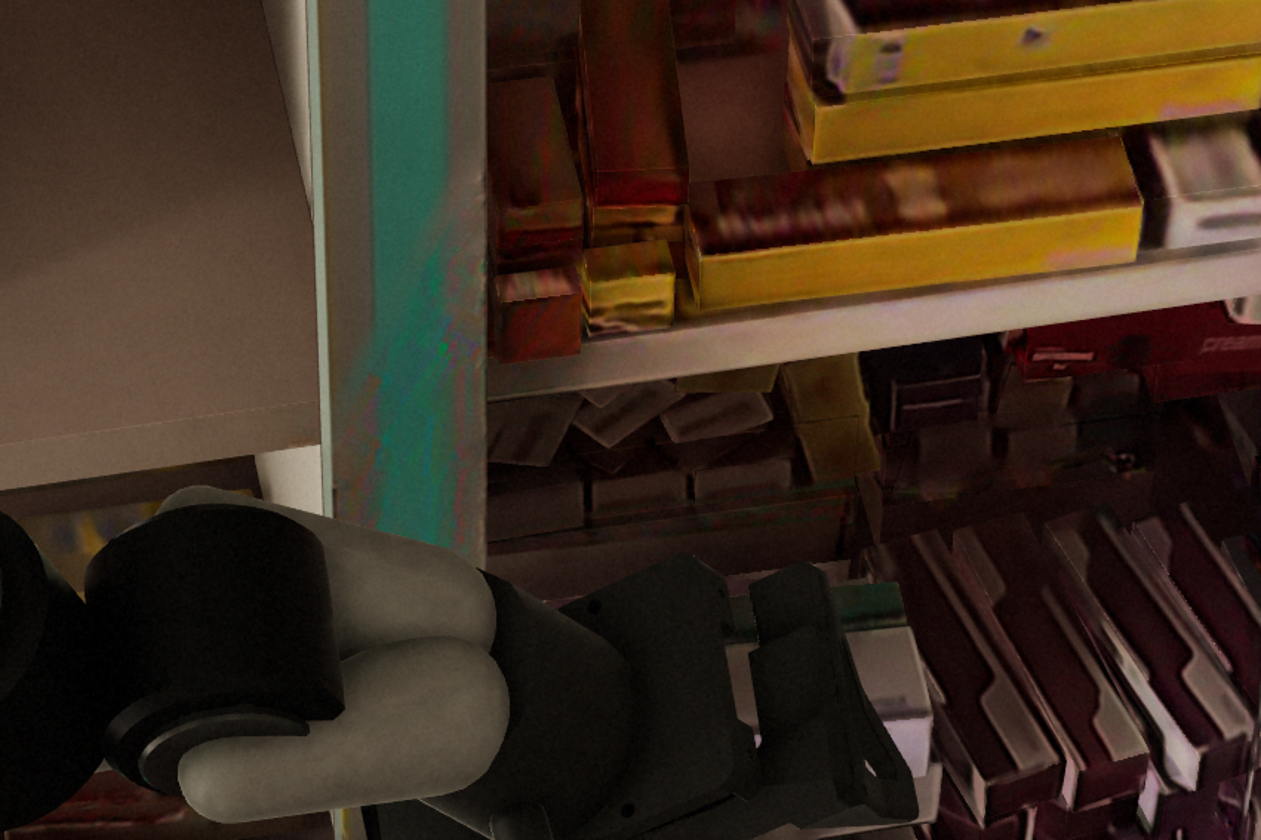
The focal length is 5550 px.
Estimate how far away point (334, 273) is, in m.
1.535
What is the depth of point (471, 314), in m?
1.558
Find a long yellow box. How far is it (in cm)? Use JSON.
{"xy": [762, 240], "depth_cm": 162.8}
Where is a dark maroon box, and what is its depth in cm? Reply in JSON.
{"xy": [1106, 569], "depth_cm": 188.0}
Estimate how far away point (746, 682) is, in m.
1.792
